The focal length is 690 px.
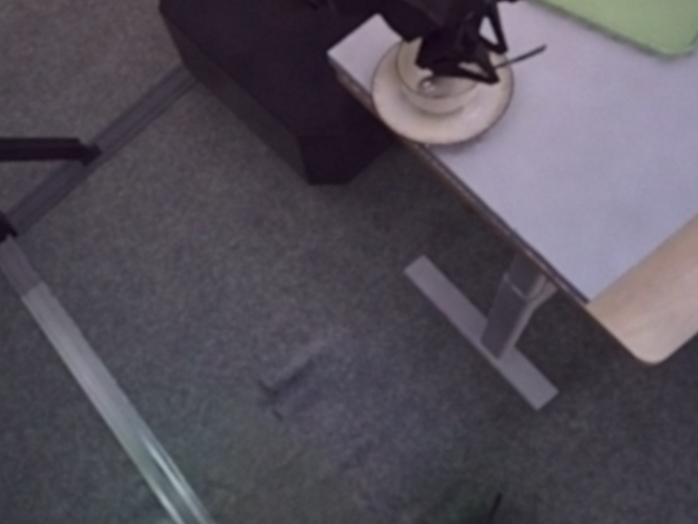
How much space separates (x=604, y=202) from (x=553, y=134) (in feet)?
0.370

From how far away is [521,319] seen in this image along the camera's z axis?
119.0 cm

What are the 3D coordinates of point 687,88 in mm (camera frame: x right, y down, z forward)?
(426, -216, 956)

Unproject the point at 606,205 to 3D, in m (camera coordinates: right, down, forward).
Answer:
(0.315, -0.066, 0.903)

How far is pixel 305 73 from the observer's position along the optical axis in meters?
1.483

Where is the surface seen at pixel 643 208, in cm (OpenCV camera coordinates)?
(35.6, -6.1, 89.7)

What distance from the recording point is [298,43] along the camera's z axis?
151.3 centimetres

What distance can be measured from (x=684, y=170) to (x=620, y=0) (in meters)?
0.263

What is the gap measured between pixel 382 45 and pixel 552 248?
380 millimetres

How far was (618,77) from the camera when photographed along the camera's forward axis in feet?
3.183

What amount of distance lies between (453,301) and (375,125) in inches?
16.12

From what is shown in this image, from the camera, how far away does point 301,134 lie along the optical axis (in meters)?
1.428

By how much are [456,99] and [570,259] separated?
9.58 inches

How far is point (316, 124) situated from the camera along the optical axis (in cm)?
143.5

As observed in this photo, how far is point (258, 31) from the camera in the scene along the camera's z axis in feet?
5.034

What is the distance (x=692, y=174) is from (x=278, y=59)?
886 mm

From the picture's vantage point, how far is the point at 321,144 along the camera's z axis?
1453 millimetres

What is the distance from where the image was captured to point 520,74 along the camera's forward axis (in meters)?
0.985
